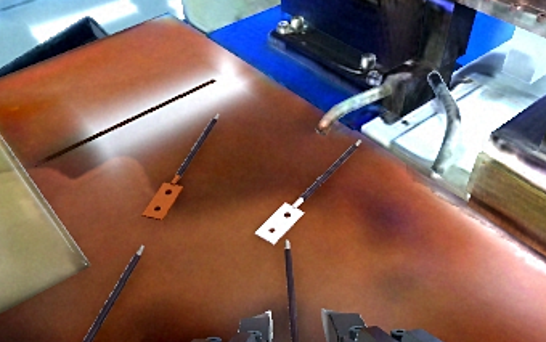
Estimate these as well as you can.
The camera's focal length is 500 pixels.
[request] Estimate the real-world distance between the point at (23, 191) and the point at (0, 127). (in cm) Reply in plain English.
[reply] As the crow flies, the point at (23, 191) to the point at (0, 127) is 8.7cm.
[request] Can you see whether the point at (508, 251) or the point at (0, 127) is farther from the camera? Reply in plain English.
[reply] Of the point at (508, 251) and the point at (0, 127), the more distant from the viewpoint is the point at (0, 127).
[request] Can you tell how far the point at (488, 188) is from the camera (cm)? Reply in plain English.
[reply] The camera sees the point at (488, 188) at a depth of 27.8cm.
